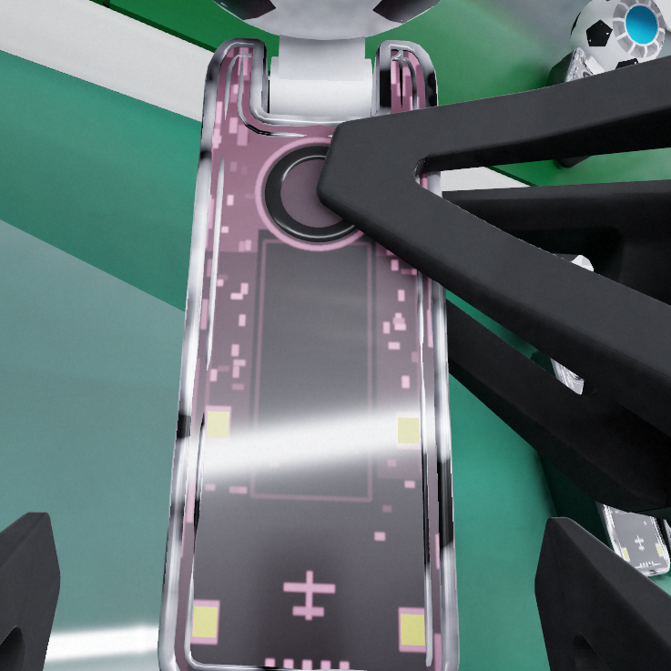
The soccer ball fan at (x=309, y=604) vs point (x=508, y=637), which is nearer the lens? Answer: That would be the soccer ball fan at (x=309, y=604).
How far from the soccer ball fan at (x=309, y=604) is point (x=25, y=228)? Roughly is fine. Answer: Somewhere around 18 cm.
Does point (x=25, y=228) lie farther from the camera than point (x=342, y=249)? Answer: Yes
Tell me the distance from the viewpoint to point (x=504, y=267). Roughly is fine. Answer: Around 11 cm.
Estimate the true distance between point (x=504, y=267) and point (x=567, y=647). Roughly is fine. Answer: 5 cm or so.
